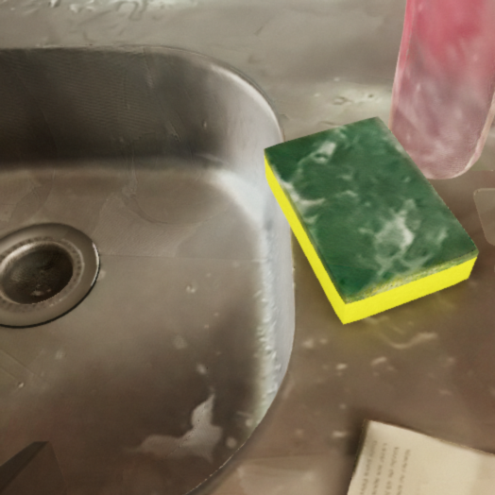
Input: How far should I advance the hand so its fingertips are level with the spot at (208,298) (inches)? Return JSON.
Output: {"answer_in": 11}
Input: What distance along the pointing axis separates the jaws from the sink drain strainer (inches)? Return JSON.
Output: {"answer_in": 12}
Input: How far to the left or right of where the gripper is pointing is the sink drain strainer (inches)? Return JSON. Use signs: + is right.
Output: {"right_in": -8}
